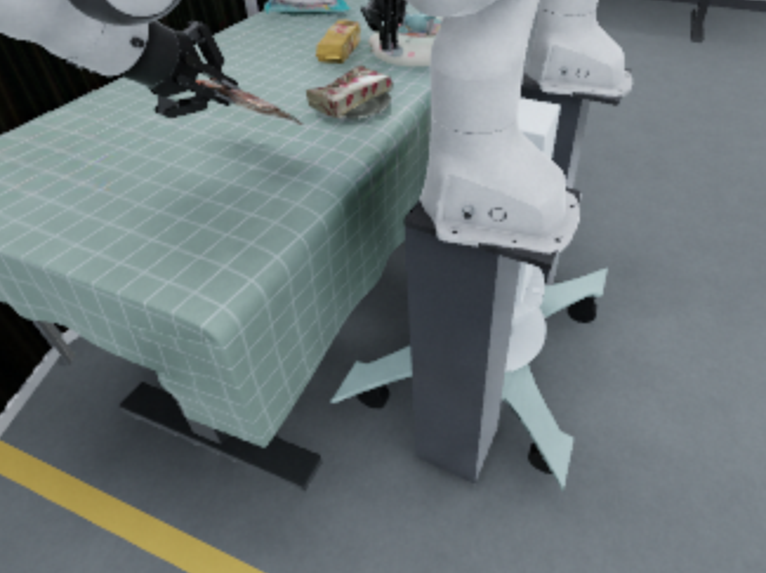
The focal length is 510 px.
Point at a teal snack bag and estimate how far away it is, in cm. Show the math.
Pixel: (298, 8)
Opposite edges: (266, 4), (345, 4)
Apparent size = 345 − 266 = 79 px
Real size ≈ 20.7 cm
Depth = focal length × real size ÷ apparent size = 510 × 20.7 ÷ 79 = 133.6 cm
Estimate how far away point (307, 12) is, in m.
1.344
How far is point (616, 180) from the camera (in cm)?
199.9
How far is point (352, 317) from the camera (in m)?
1.431
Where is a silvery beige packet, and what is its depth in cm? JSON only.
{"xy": [366, 88], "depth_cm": 92.5}
